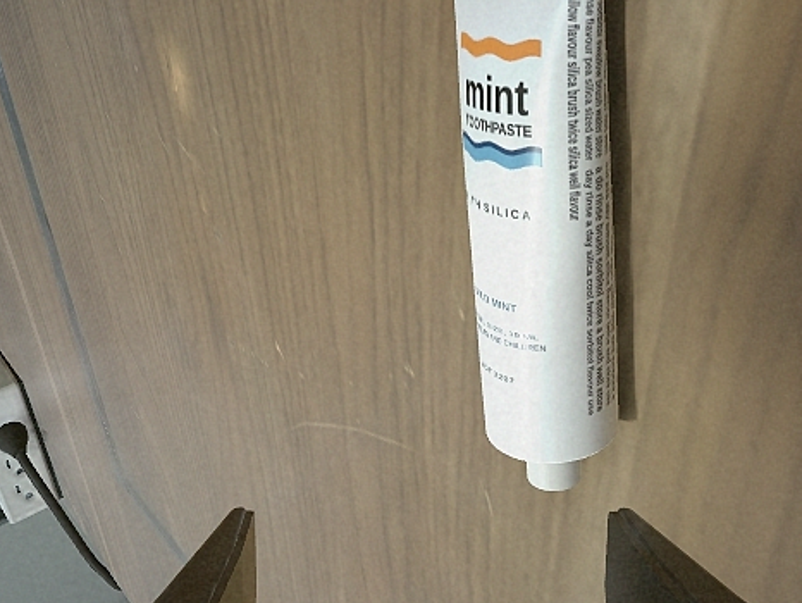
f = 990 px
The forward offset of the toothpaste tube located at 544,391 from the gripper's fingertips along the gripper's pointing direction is 41 mm.
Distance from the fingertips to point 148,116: 222 mm.
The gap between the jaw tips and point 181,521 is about 406 mm.
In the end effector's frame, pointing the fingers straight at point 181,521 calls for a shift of 102 mm to the left and 140 mm down.
